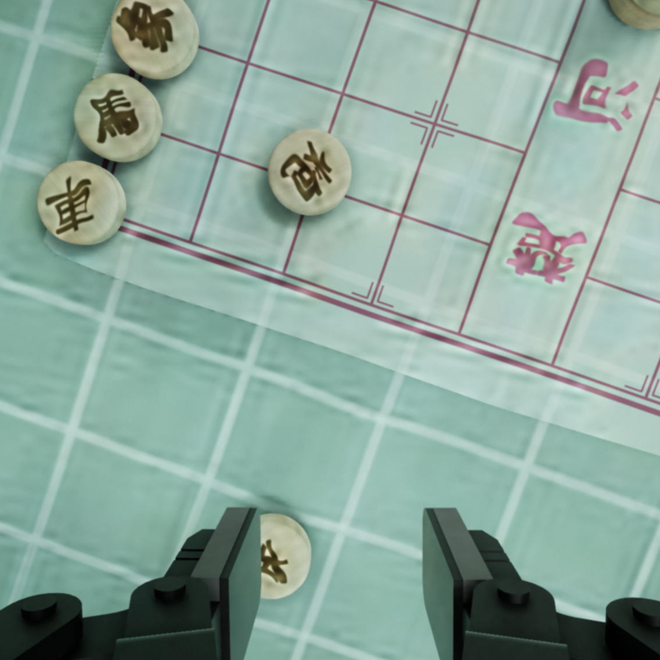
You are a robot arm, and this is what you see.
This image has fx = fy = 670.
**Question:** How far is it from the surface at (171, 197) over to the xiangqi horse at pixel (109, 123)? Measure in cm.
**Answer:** 2.8 cm

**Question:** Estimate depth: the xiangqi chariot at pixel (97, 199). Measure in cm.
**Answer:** 20.0 cm

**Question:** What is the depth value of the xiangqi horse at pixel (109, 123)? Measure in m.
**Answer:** 0.198 m

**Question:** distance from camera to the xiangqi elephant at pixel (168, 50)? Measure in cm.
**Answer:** 19.6 cm

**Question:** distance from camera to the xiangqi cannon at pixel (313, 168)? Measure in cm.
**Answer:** 19.8 cm

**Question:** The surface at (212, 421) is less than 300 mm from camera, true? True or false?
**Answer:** true

